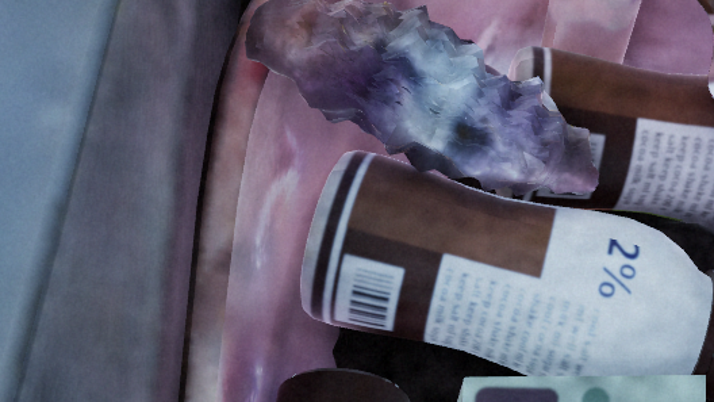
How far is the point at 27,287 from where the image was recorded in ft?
0.500

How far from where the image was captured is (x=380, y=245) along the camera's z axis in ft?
0.939

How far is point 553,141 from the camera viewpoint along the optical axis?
0.940 feet

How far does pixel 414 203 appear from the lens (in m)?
0.291

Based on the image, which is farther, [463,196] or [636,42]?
[636,42]

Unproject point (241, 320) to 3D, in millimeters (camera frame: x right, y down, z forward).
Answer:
(-33, 34, 291)

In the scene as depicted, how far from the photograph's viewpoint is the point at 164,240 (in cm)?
26.4

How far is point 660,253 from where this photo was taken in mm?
283

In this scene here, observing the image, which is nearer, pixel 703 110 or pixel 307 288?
pixel 307 288

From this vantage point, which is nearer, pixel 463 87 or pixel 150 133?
pixel 150 133

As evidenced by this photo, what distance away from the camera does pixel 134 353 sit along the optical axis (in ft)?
0.761

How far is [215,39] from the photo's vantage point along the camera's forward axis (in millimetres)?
345

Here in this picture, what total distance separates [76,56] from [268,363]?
0.156 metres

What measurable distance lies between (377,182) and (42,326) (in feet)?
0.499

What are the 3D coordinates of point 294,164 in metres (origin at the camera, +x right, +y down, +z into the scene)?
(-0.021, -0.012, 0.331)

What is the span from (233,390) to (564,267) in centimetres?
9.9

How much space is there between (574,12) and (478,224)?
11.8 cm
